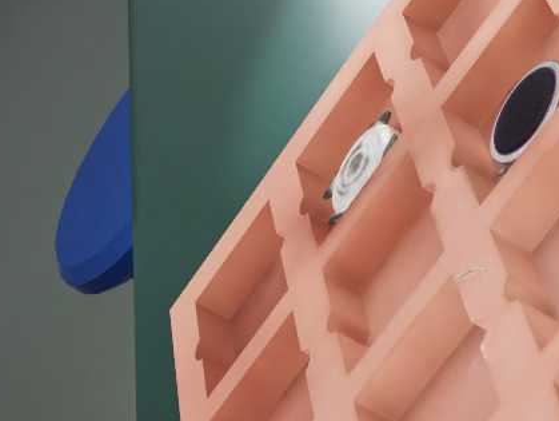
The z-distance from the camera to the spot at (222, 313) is ninety-one centimetres.
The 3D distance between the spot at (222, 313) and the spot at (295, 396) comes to eleven centimetres.
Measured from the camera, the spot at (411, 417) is seventy-one centimetres away.
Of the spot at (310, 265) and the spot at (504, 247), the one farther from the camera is the spot at (310, 265).
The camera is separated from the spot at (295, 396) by eighty-one centimetres.
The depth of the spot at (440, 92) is seventy-seven centimetres.
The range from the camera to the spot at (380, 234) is seventy-nine centimetres.
